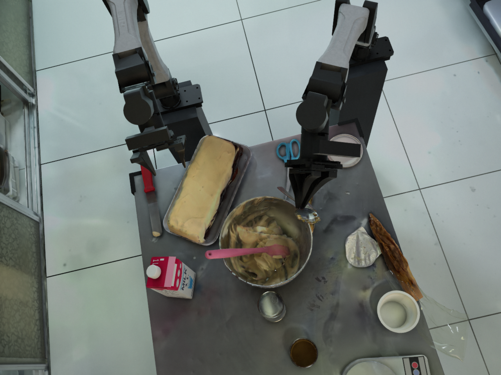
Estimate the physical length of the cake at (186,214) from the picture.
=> Roughly 1.0 ft.
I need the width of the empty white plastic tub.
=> Roughly 0.3 ft.
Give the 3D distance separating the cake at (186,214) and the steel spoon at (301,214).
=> Roughly 1.4 ft.
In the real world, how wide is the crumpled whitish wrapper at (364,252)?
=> Roughly 0.3 ft.
